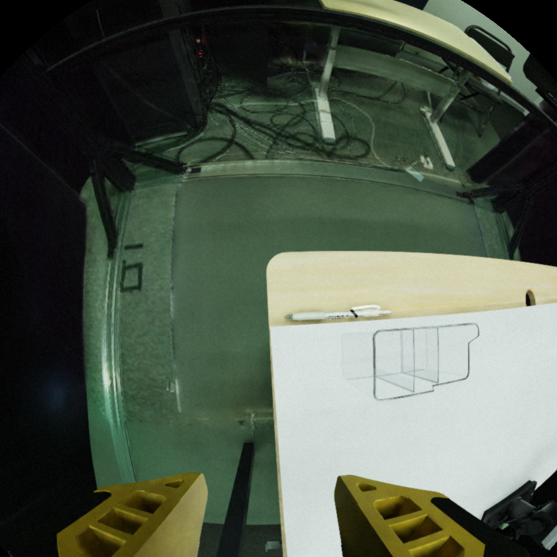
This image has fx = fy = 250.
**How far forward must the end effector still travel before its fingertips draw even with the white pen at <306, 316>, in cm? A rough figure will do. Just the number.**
24

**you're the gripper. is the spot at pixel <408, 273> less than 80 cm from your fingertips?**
yep

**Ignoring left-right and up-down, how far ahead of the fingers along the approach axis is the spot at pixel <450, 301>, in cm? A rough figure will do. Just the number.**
26

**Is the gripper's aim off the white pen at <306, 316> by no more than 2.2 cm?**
nope

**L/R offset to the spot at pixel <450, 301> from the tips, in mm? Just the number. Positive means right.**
+273

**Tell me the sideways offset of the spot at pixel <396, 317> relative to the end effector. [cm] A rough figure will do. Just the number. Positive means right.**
+17

